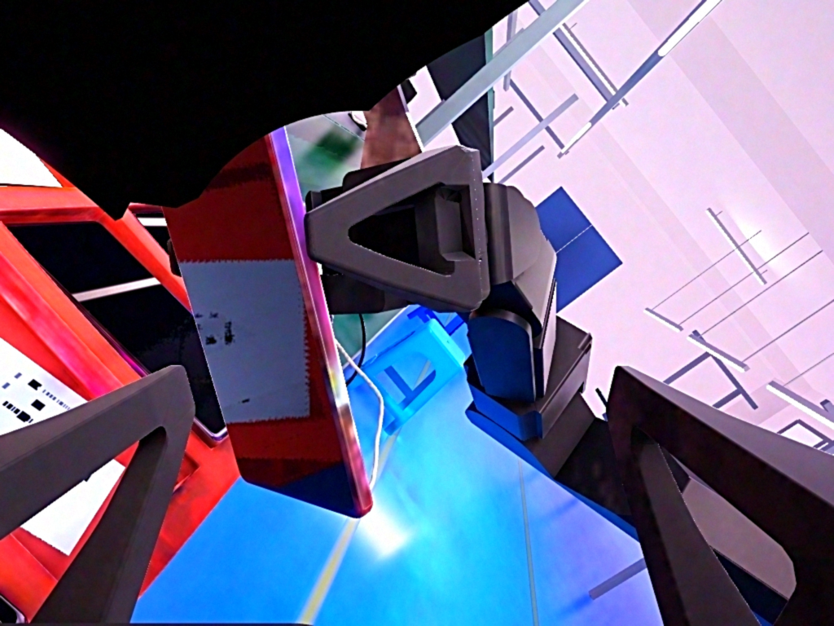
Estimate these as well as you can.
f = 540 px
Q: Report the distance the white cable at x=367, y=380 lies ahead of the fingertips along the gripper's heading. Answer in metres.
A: 0.240 m
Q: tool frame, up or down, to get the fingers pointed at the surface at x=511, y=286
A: down
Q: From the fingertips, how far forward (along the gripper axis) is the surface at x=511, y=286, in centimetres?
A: 18.9 cm
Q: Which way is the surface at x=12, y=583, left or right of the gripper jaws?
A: left
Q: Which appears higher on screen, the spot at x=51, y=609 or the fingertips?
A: the fingertips
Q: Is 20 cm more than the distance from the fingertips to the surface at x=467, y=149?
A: yep
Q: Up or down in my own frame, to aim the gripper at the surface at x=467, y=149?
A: up
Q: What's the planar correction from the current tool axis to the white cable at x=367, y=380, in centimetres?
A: left 3.5 cm, then down 18.7 cm
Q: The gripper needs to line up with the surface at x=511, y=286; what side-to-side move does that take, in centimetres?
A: right 6.1 cm
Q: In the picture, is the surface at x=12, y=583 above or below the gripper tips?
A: below
